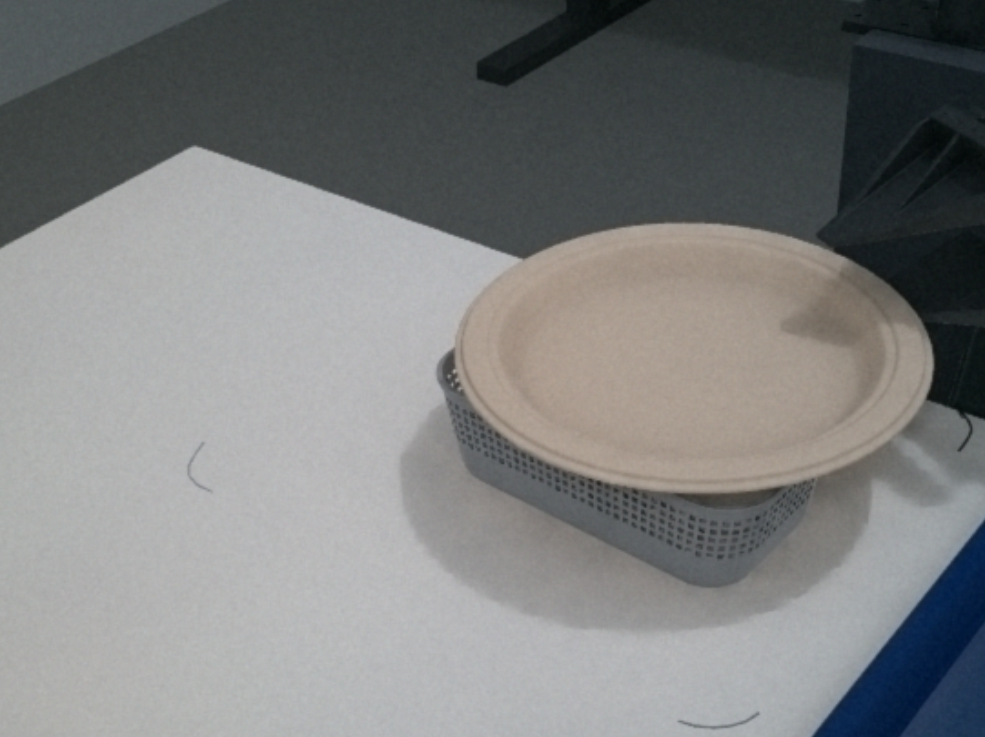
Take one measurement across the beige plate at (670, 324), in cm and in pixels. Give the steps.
Actual size ≈ 22.3 cm
Opposite edges: (455, 358), (934, 358)
Apparent size = 934 - 455 = 479 px
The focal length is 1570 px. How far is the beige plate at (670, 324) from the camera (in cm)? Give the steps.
Depth = focal length * actual size / apparent size = 1570 * 22.3 / 479 = 73.1 cm
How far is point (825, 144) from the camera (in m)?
2.694
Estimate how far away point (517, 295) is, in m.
0.799
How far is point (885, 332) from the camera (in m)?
0.752
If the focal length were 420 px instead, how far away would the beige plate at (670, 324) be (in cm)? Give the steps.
Depth = focal length * actual size / apparent size = 420 * 22.3 / 479 = 19.6 cm
